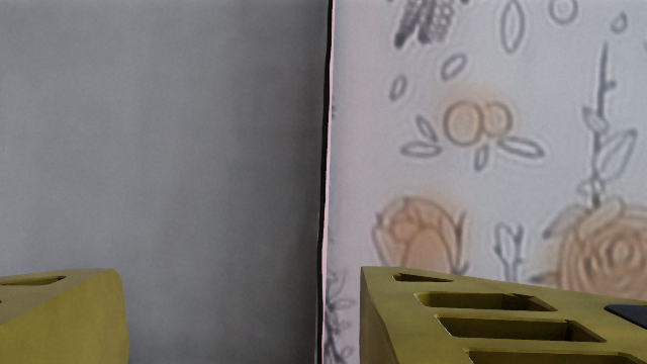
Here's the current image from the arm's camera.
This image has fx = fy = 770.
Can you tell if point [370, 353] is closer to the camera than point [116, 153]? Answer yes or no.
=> Yes
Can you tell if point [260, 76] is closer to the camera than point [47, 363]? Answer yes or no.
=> No
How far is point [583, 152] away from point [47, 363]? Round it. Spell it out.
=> Five inches
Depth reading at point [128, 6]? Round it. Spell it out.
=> Six inches
